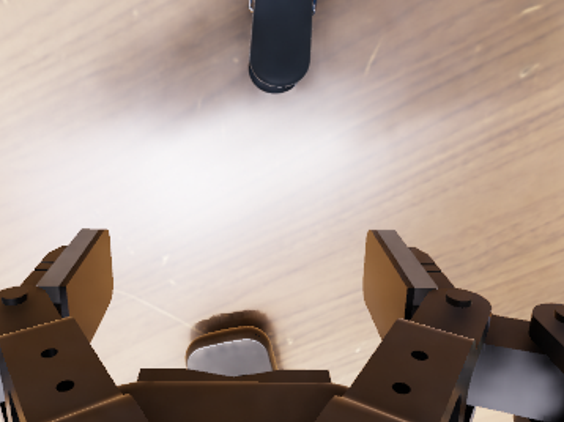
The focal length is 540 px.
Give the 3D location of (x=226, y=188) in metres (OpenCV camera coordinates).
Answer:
(-0.025, -0.010, 0.239)

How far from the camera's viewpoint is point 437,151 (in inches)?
9.44

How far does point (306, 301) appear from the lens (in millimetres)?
261

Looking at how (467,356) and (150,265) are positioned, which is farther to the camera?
(150,265)

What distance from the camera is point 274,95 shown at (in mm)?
227

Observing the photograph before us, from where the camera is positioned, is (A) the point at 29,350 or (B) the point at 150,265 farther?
(B) the point at 150,265

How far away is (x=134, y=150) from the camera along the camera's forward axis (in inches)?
9.09

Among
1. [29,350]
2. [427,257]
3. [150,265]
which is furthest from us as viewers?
[150,265]

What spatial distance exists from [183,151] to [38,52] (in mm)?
73

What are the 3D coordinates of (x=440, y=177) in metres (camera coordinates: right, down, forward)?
(0.069, -0.015, 0.244)

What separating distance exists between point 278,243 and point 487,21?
0.127m

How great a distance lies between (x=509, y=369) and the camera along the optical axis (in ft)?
0.347

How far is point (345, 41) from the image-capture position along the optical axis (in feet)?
0.725

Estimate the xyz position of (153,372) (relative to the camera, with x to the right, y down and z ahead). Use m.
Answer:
(-0.021, 0.026, 0.087)

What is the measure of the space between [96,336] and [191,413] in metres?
0.202

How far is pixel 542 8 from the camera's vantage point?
222 mm

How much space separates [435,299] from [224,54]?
0.147 meters

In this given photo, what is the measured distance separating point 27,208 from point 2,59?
0.066 m

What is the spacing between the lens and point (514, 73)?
9.06 inches

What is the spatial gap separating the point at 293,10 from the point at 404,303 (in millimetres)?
119

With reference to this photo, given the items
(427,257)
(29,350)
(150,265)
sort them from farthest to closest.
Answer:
(150,265) > (427,257) > (29,350)

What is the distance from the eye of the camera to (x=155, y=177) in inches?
9.27
